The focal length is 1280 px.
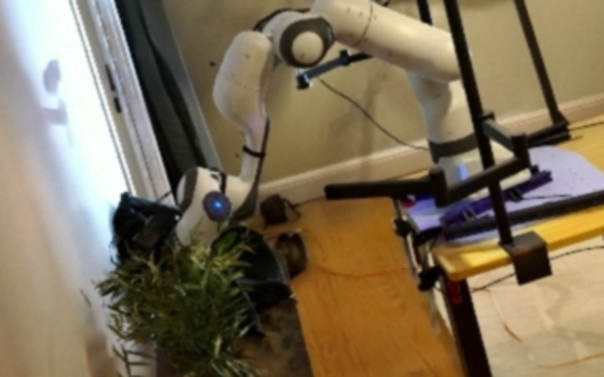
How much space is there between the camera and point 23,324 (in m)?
1.807

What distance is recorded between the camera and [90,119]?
319.2cm

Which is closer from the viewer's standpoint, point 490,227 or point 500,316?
point 490,227

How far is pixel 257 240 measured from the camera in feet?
10.918

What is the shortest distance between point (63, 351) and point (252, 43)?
94.6 cm

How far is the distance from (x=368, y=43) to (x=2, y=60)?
89.8cm

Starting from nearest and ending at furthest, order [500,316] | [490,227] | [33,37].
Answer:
[33,37] → [490,227] → [500,316]

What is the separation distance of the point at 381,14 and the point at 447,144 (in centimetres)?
34.2

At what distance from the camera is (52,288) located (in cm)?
209.0

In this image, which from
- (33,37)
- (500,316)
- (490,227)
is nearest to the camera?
(33,37)

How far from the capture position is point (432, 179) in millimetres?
2368

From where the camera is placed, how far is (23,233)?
1984mm

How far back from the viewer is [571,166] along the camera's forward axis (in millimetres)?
3064

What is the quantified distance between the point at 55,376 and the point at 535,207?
128.3 cm

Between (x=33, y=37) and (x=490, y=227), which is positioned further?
(x=490, y=227)

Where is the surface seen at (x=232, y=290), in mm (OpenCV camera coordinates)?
(-128, 188, 2351)

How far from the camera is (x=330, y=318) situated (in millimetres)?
4839

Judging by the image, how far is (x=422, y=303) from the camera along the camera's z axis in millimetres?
4760

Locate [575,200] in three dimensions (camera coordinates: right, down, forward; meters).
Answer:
(0.595, 0.027, 2.794)

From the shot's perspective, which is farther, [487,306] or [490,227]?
[487,306]

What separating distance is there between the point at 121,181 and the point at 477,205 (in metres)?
1.121

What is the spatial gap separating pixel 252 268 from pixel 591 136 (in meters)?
0.922

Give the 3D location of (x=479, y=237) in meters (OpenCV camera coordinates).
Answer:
(0.389, 0.108, 2.813)
